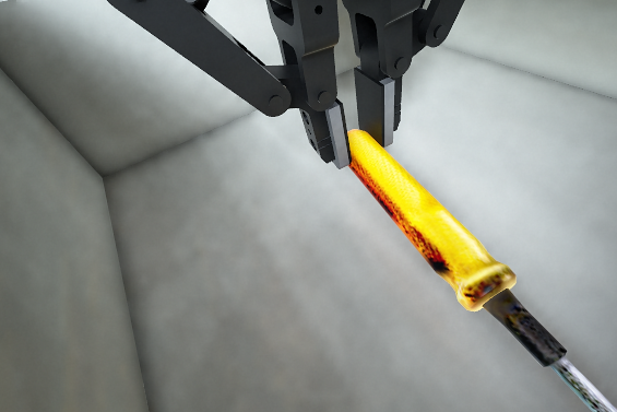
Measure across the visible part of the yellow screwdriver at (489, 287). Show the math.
Actual size ~ 1.9 cm
Edges: (468, 310), (509, 266)
Size in the image = sqrt((509 - 468)**2 + (310 - 266)**2) = 60 px
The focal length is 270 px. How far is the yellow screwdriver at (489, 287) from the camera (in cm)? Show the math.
Distance = focal length * actual size / size in the image = 270 * 1.9 / 60 = 8.6 cm
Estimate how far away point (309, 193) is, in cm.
18.3
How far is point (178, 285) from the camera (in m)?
0.146
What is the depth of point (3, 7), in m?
0.140
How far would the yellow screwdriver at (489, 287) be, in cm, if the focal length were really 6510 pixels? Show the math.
Distance = focal length * actual size / size in the image = 6510 * 1.9 / 60 = 206.2 cm
